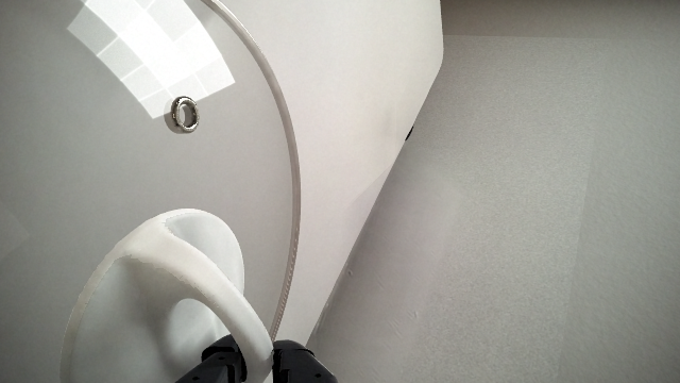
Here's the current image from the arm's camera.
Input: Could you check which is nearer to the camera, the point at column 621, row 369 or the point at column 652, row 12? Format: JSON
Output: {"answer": "point at column 621, row 369"}
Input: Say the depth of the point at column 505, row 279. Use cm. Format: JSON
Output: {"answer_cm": 55.4}
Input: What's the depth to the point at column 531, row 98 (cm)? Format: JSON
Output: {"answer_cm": 75.5}
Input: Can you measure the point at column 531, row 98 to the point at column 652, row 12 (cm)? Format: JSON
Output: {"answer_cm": 30.2}
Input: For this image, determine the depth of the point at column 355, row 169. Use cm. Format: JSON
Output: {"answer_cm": 60.1}
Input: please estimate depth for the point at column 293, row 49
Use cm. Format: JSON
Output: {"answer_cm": 43.6}
